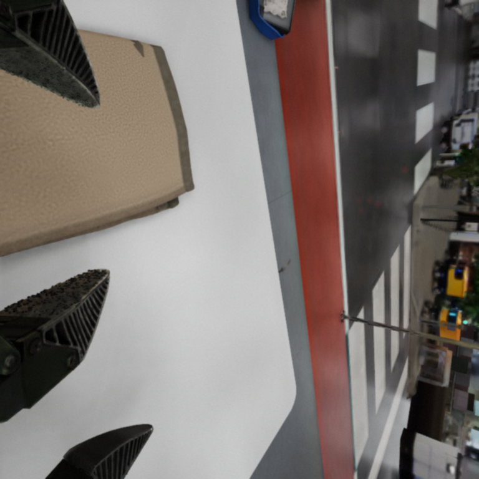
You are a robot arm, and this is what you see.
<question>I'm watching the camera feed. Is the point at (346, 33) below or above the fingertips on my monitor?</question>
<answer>above</answer>
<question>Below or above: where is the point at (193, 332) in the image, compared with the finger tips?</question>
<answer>below</answer>
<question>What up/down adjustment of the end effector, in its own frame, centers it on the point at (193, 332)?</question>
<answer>down by 0.187 m</answer>
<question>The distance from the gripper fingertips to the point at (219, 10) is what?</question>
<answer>0.353 m</answer>
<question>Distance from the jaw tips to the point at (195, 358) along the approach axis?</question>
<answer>0.221 m</answer>
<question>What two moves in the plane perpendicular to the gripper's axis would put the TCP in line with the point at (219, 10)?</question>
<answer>right by 0.029 m, up by 0.231 m</answer>
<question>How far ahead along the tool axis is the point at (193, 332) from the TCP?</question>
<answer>0.218 m</answer>
